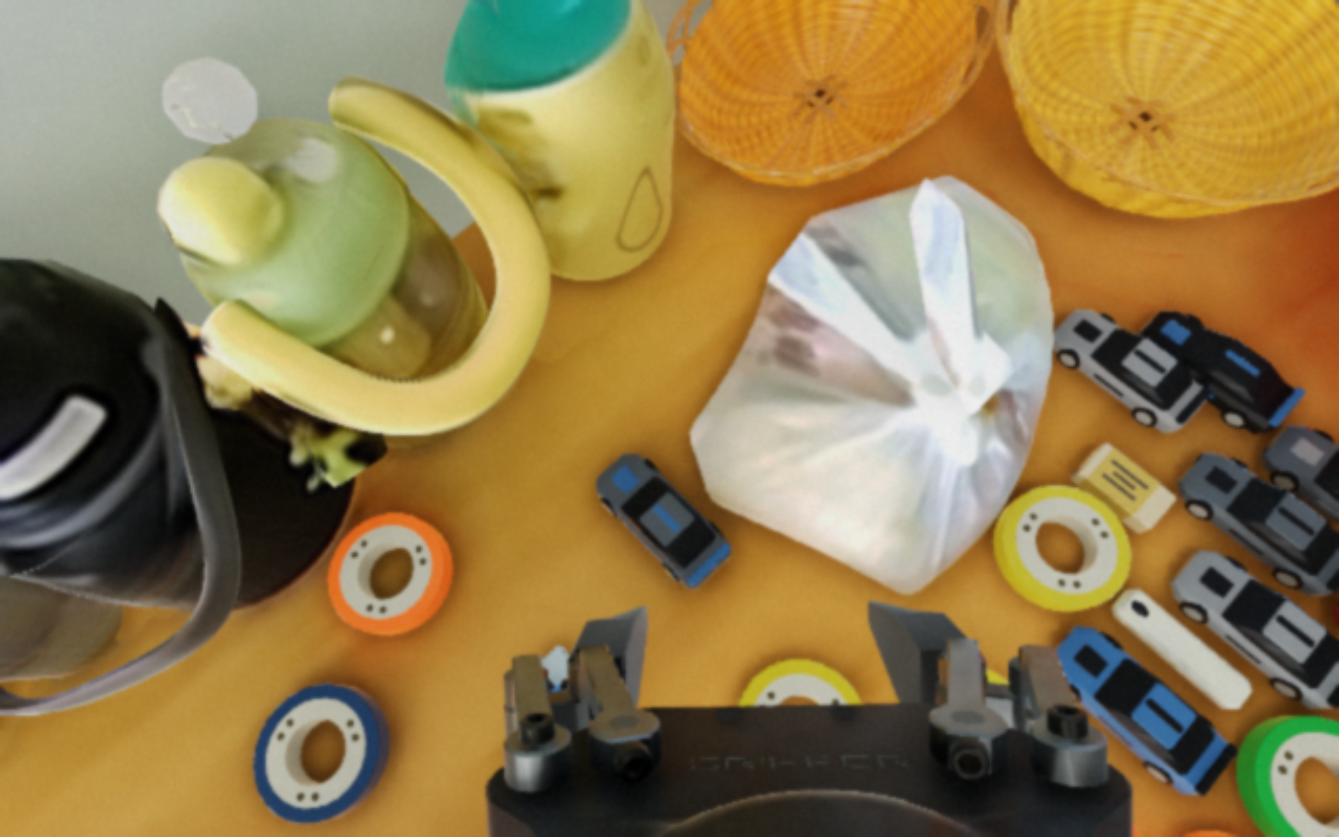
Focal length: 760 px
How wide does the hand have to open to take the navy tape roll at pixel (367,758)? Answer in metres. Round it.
0.05 metres.

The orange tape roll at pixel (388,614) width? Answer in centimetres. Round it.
5 centimetres.

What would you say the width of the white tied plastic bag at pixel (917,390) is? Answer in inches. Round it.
5 inches.

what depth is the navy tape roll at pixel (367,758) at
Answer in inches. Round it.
12 inches.

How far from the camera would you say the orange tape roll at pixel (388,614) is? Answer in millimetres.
329 millimetres.

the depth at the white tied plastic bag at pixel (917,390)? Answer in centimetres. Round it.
30 centimetres.

